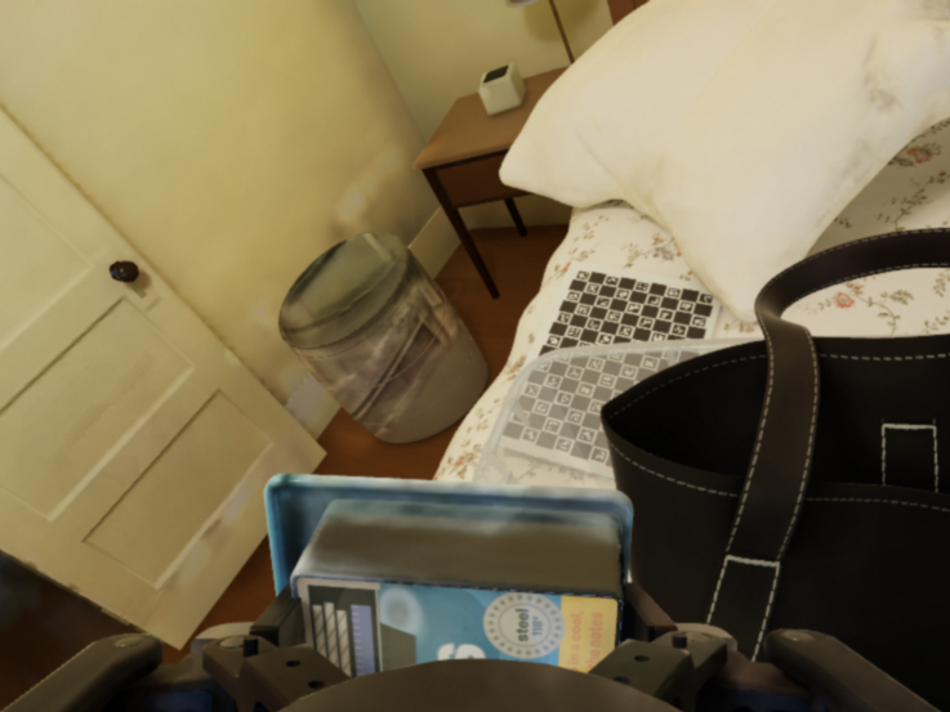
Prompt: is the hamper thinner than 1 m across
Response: yep

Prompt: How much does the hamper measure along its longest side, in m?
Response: It's about 0.66 m long.

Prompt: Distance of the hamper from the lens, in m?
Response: 2.11 m.

